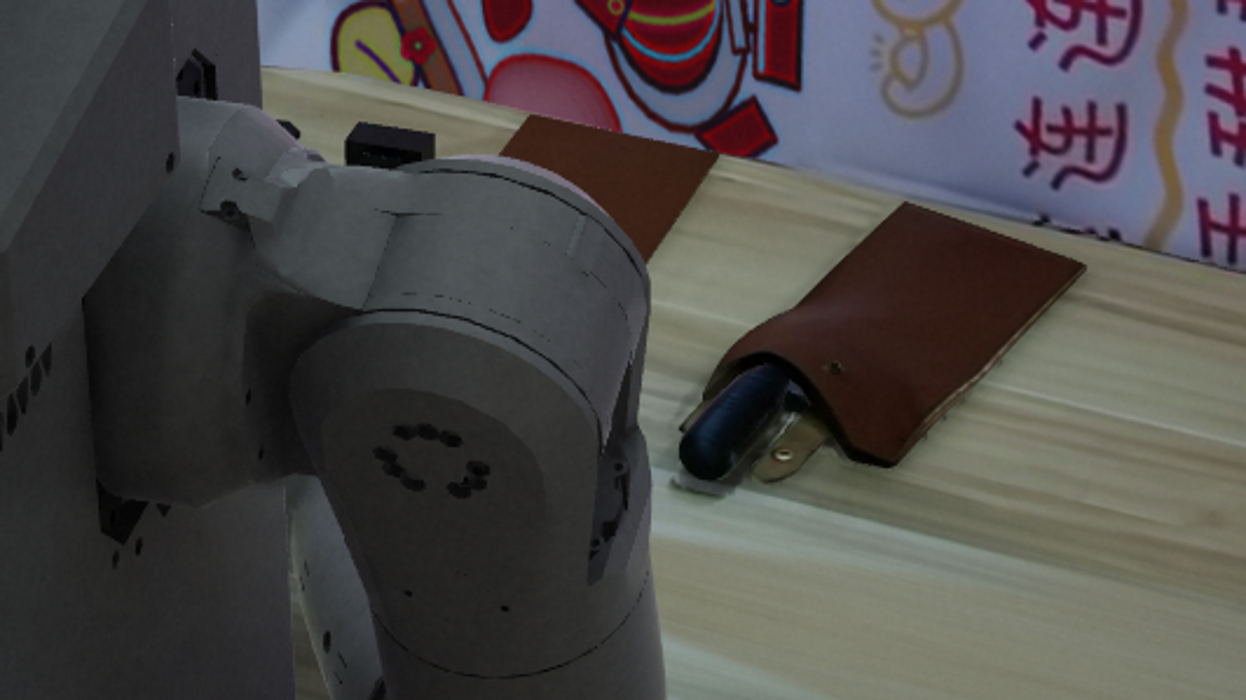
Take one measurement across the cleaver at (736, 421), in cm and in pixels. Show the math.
Actual size ≈ 3.2 cm
Endpoints: (714, 400), (757, 442)
Size in the image = √((757 - 714)² + (442 - 400)²) = 60 px
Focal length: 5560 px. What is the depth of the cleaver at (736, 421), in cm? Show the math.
Depth = focal length × actual size / size in the image = 5560 × 3.2 / 60 = 296.5 cm
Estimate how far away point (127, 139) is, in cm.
191.8
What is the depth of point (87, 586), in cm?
208.8
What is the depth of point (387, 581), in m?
2.136
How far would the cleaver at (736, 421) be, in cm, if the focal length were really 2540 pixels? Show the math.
Depth = focal length × actual size / size in the image = 2540 × 3.2 / 60 = 135.5 cm
